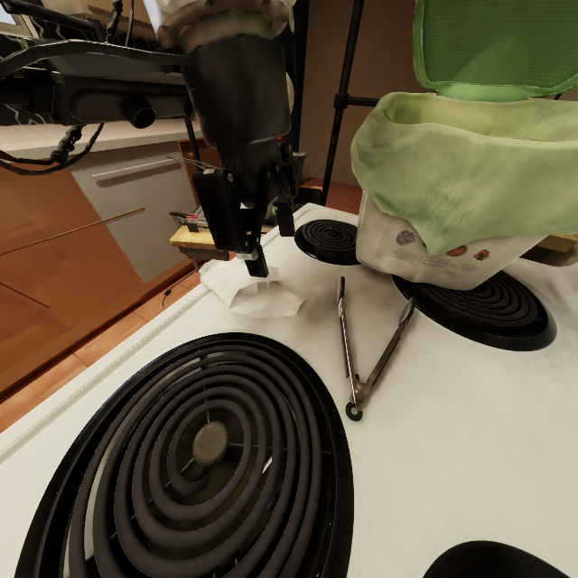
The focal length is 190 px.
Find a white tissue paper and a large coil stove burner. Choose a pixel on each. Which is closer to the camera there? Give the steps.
White tissue paper: pixel (262, 292), depth ≈ 30.4 cm
Large coil stove burner: pixel (206, 449), depth ≈ 16.4 cm
Compare the depths: 16.4 < 30.4
Closer to the camera: large coil stove burner
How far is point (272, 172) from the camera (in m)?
0.185
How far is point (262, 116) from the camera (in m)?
0.132
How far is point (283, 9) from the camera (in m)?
0.114
